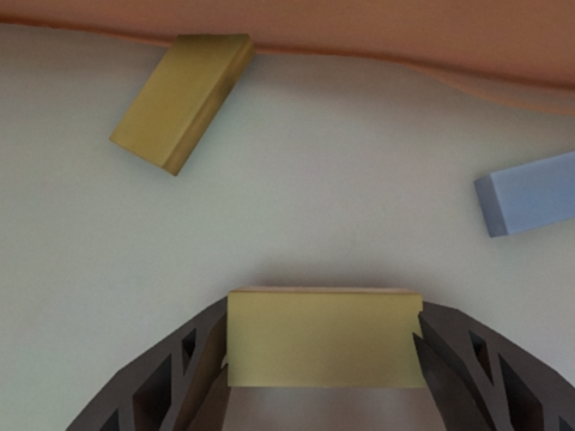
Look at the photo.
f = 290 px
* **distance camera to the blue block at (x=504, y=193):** 12.5 centimeters
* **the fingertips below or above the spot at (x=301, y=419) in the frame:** above
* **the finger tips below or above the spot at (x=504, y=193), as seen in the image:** below
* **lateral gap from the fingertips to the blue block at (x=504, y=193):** 7.8 centimeters to the right
